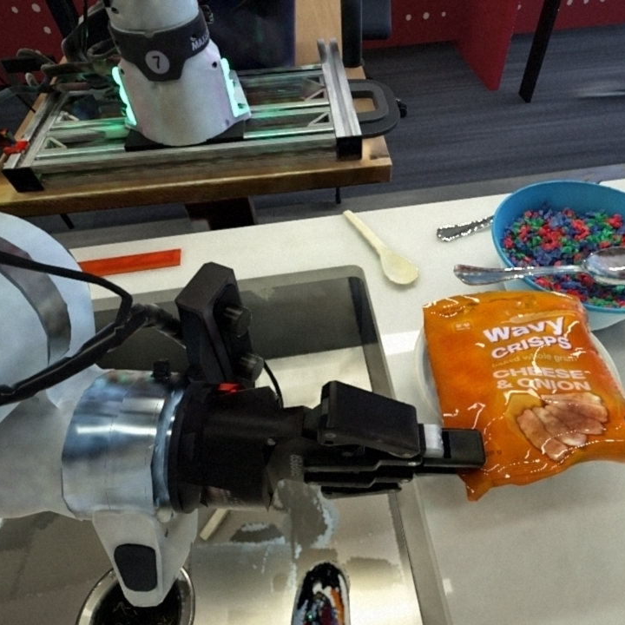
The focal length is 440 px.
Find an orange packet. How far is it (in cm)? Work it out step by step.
Location: (555, 411)
Edges: (439, 404), (610, 368)
Apparent size = √((610 - 439)² + (404 - 368)²) = 175 px
Actual size ≈ 11.8 cm
Depth = focal length · actual size / apparent size = 440 · 11.8 / 175 = 29.7 cm
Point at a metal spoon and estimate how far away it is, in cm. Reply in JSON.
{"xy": [617, 258], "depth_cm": 42.2}
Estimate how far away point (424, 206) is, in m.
0.548
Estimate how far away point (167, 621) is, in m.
0.451
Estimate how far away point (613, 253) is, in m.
0.424
